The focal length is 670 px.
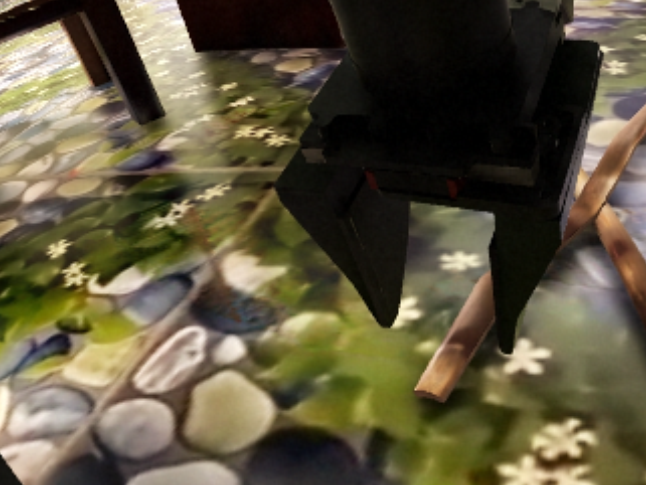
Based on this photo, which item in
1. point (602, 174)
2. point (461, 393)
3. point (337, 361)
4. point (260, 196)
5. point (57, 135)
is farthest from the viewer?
point (57, 135)

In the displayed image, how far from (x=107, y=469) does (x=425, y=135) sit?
18.6 centimetres

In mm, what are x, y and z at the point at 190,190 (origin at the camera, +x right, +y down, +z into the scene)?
(-95, -38, 475)

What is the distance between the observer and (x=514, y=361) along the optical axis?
0.275 m

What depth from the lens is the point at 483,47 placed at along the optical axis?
0.647 feet

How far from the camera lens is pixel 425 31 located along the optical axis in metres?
0.190

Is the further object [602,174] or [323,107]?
[602,174]

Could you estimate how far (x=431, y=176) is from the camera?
0.662 ft

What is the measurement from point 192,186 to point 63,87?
0.482 m

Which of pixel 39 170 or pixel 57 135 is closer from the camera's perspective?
pixel 39 170

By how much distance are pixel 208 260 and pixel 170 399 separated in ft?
0.373

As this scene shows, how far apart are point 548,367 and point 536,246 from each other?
0.288 feet

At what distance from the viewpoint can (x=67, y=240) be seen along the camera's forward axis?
0.450m

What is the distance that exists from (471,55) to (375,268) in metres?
0.097

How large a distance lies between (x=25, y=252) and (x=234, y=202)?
15.8 cm

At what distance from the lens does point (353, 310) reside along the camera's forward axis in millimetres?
324

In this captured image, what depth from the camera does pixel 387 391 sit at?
0.274m

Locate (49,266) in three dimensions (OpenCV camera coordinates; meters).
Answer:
(-0.183, 0.015, 0.423)

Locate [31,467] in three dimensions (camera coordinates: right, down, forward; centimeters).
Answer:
(-12.9, 10.1, 26.7)

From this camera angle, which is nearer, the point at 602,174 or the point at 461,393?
the point at 461,393

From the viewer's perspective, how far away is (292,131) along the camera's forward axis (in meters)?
0.529

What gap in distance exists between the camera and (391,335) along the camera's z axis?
304 mm

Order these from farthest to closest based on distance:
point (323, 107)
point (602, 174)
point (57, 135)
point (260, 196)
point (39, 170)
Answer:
point (57, 135) → point (39, 170) → point (260, 196) → point (602, 174) → point (323, 107)
